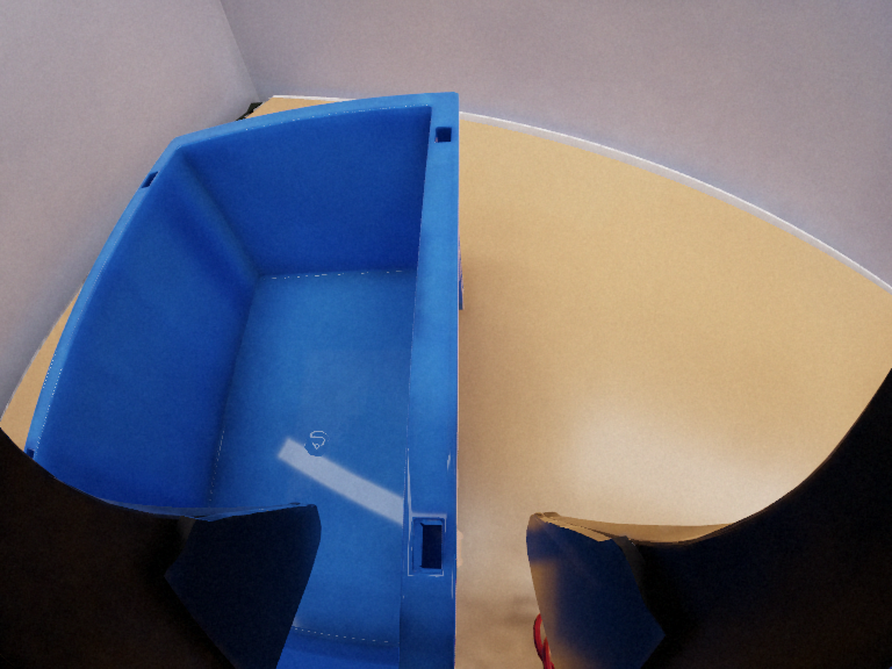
Q: Am I closer to the point at (616, 257) or to the point at (367, 307)? Answer in a sentence.
A: Among the point at (616, 257) and the point at (367, 307), the end effector's fingertips are closer to the point at (367, 307).
Q: tool tip to the point at (644, 238), in tool frame
Answer in a sentence.
A: To land the fingertips on the point at (644, 238), translate the gripper 144 millimeters right, 43 millimeters up and 190 millimeters forward.
